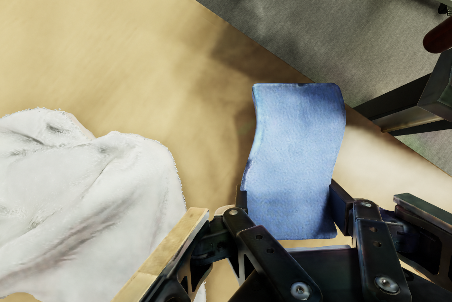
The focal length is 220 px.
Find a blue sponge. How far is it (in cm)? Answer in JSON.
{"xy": [316, 127], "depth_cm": 15.1}
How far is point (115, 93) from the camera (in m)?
0.20
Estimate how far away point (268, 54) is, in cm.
20.7
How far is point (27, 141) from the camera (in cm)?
16.7
